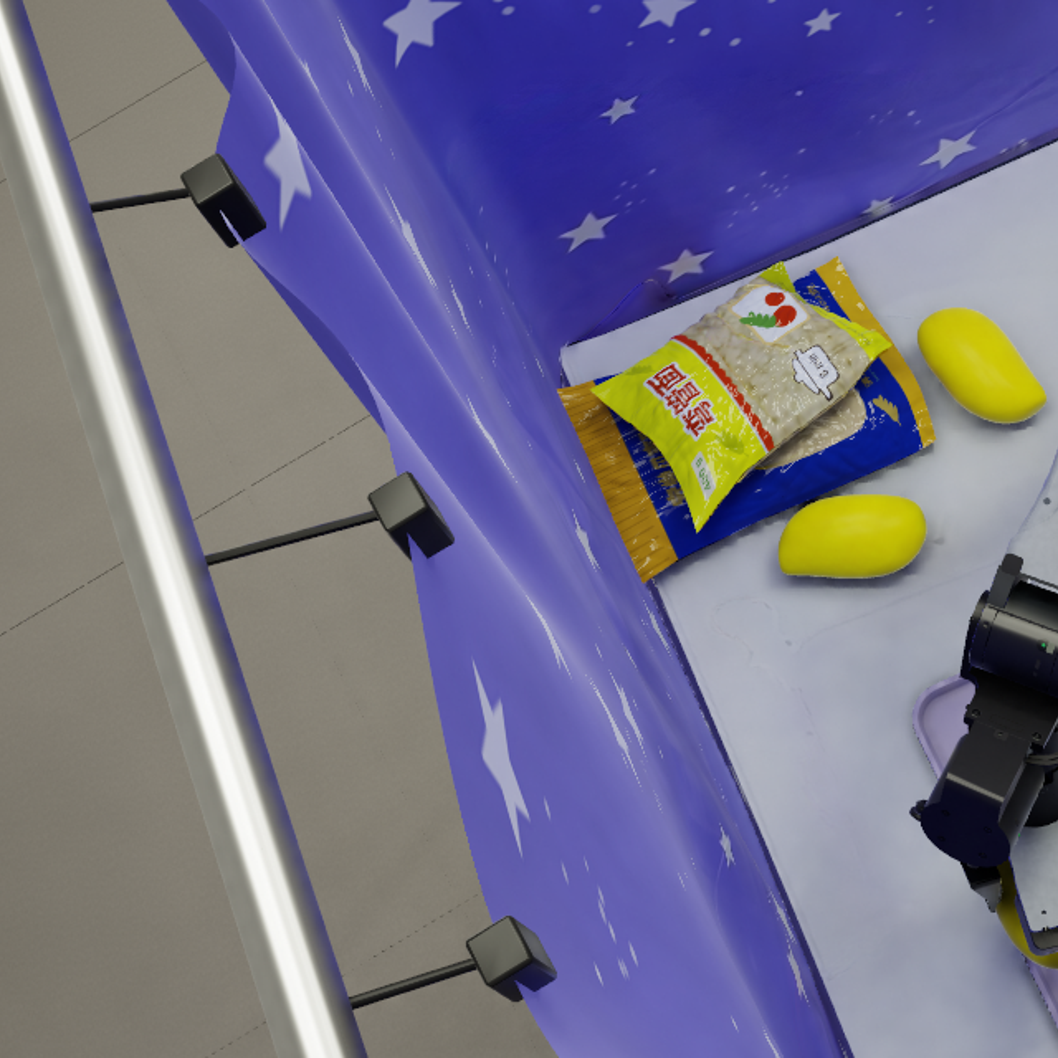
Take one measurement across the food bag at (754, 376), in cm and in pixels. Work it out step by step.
Physical span ~ 17.6 cm
Edge pixels: (659, 449), (836, 315)
Apparent span = sqrt((836 - 659)**2 + (449 - 315)**2) = 222 px
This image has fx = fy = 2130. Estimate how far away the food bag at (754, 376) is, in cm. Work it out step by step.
Depth = focal length * physical span / apparent span = 2130 * 17.6 / 222 = 168.9 cm
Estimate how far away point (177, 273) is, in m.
2.75
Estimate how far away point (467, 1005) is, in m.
2.34
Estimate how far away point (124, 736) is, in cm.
253.4
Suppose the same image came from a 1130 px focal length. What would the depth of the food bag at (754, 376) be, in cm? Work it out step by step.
Depth = focal length * physical span / apparent span = 1130 * 17.6 / 222 = 89.6 cm
